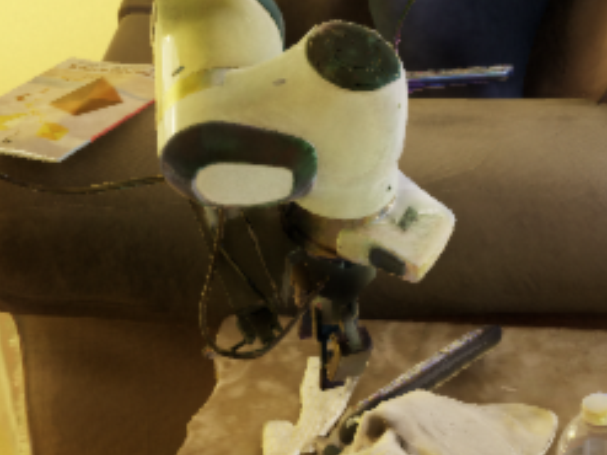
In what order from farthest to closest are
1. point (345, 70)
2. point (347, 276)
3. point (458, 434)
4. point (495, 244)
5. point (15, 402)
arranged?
point (15, 402)
point (495, 244)
point (458, 434)
point (347, 276)
point (345, 70)

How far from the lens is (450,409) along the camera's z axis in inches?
80.01

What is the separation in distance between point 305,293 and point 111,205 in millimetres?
433

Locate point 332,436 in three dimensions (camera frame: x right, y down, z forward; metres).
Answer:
(0.027, 0.188, 2.080)

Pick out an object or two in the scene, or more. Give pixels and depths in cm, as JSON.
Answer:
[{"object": "book", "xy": [50, 114], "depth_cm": 228.7}]

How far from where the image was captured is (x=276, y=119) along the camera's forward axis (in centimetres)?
161.7

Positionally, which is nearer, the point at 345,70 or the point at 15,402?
the point at 345,70

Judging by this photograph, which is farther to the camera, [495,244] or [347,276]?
[495,244]

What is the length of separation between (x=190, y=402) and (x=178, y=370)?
54 millimetres

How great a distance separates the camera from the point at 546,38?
243.6cm

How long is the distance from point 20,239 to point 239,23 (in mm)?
634

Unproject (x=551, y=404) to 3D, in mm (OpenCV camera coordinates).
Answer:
(227, 162, 2111)

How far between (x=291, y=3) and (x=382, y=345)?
30.37 inches

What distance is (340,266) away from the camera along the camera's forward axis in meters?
1.74

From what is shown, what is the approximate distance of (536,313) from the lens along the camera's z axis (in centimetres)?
231.9

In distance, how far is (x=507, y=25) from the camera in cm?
239.8

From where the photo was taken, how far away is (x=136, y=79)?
234.9cm

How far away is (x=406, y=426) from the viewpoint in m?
1.97
